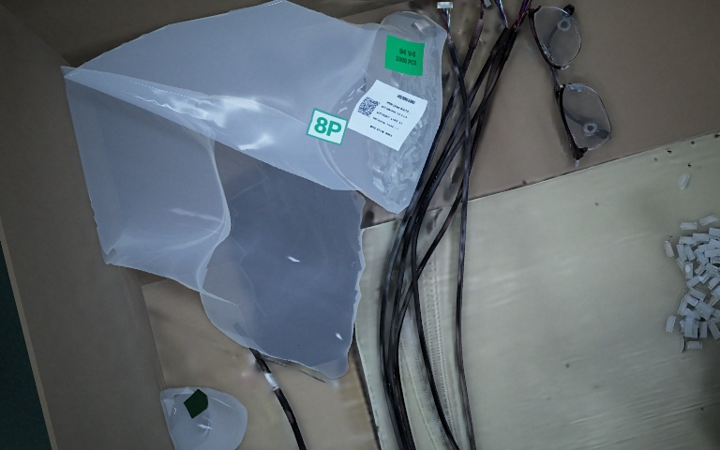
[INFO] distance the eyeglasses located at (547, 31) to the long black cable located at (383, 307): 0.28 metres
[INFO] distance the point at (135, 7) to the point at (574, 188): 0.46 metres
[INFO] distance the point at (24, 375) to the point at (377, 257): 0.87 metres
